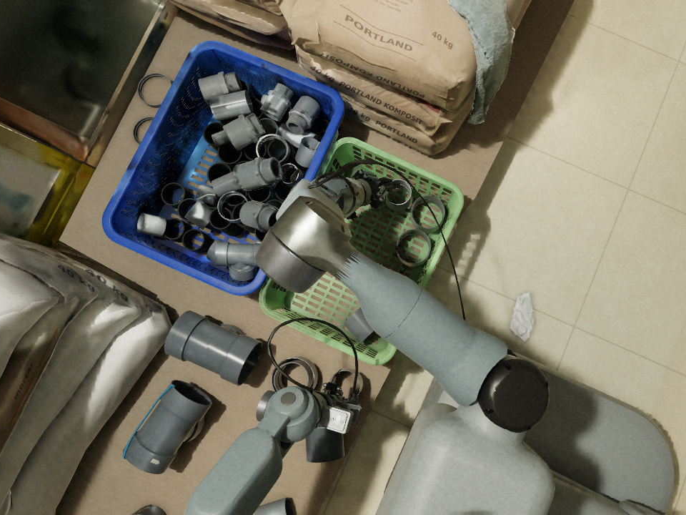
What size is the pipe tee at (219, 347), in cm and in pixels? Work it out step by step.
Actual span: about 21.2 cm
Edges: (171, 326), (255, 364)
Apparent span = sqrt((255 - 171)^2 + (364 - 326)^2) = 92 px
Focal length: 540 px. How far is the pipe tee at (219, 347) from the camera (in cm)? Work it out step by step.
Distance = focal length * actual span / apparent span = 540 * 21.2 / 92 = 124.4 cm
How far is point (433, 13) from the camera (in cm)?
103.1
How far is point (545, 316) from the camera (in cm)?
151.6
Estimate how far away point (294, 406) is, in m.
0.938
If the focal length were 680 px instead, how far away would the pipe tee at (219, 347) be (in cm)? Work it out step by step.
Distance = focal length * actual span / apparent span = 680 * 21.2 / 92 = 156.7 cm
